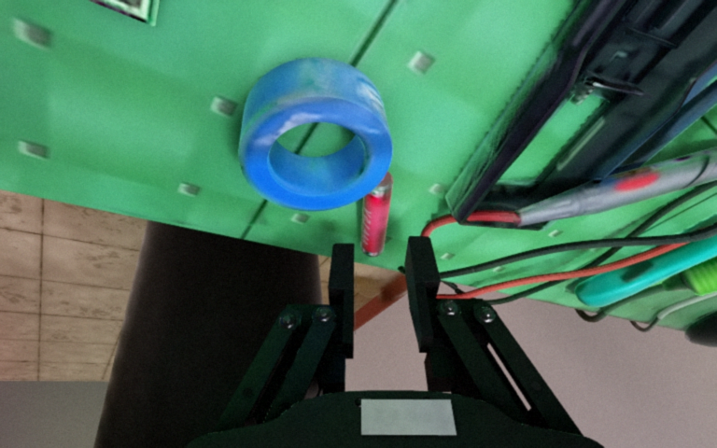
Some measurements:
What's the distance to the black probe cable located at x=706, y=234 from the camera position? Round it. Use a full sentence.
The distance between the lens and the black probe cable located at x=706, y=234 is 12cm.
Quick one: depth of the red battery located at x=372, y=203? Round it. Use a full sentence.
The red battery located at x=372, y=203 is at a depth of 13cm.
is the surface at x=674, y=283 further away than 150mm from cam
yep
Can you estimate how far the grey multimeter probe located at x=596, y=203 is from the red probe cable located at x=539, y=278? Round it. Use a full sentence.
The vector from the red probe cable located at x=539, y=278 to the grey multimeter probe located at x=596, y=203 has a length of 8cm.
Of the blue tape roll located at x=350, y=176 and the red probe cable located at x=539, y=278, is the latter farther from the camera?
yep
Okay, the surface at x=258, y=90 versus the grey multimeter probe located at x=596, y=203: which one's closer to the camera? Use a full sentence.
In the comparison between the surface at x=258, y=90 and the grey multimeter probe located at x=596, y=203, the closer to the camera is the surface at x=258, y=90.
